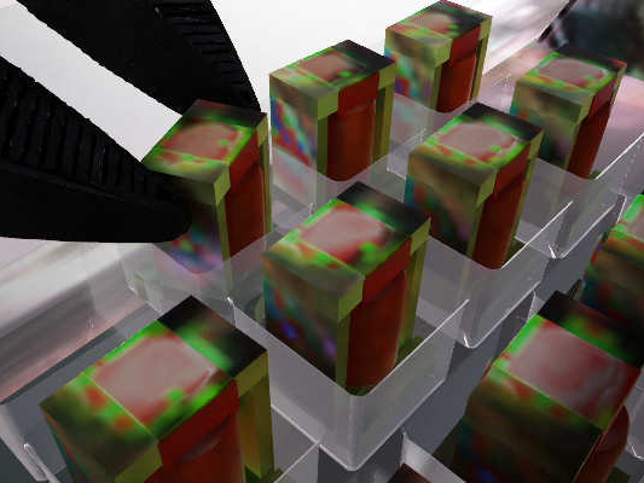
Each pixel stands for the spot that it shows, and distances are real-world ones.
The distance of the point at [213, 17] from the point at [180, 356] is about 10.7 cm.
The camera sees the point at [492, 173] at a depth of 15.8 cm.
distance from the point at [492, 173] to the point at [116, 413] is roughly 9.7 cm
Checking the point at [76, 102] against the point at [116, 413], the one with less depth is the point at [116, 413].
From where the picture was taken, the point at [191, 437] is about 11.2 cm away.
